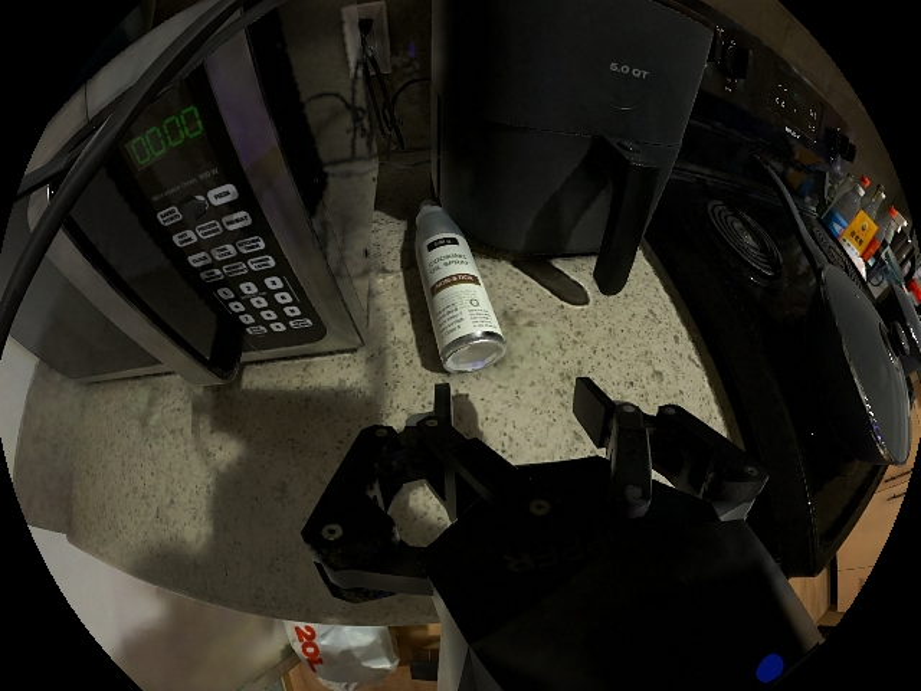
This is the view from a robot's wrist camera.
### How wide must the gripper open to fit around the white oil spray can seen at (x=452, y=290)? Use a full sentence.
The span of the white oil spray can seen at (x=452, y=290) from edge to edge is 4.9 cm.

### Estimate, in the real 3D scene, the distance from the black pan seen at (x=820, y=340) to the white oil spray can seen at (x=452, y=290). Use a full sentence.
The segment joining the black pan seen at (x=820, y=340) and the white oil spray can seen at (x=452, y=290) has a length of 38.3 cm.

